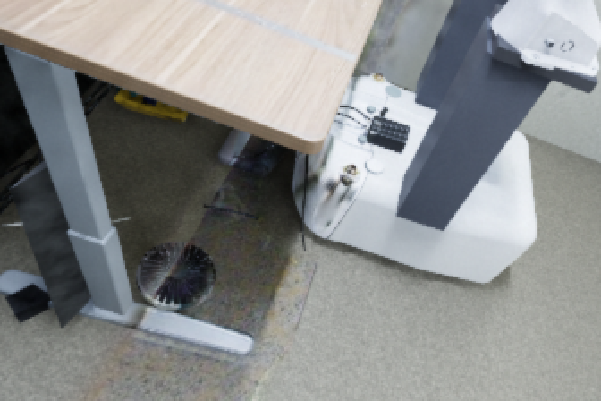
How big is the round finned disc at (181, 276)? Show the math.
Physical size ≈ 20.9 cm
Opposite edges: (136, 276), (215, 276)
Size in pixels = 215 − 136 = 79 px
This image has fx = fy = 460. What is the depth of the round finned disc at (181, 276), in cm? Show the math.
Depth = focal length × physical size / size in pixels = 460 × 20.9 / 79 = 121.7 cm
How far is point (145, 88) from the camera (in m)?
0.58
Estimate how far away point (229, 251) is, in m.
1.44
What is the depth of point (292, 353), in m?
1.30
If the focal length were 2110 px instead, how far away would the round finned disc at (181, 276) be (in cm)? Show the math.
Depth = focal length × physical size / size in pixels = 2110 × 20.9 / 79 = 558.2 cm
